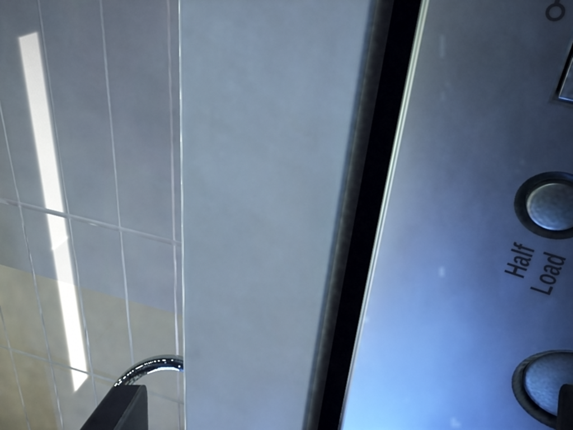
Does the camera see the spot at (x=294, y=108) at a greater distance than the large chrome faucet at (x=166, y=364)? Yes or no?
No

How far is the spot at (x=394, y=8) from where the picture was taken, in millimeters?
I'd estimate 138 mm.

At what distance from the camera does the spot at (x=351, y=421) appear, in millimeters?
It's 155 mm away.

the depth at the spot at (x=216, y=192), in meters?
Close to 0.126 m.

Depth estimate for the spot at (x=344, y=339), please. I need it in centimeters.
19.5 cm.

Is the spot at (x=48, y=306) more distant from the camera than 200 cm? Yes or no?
No

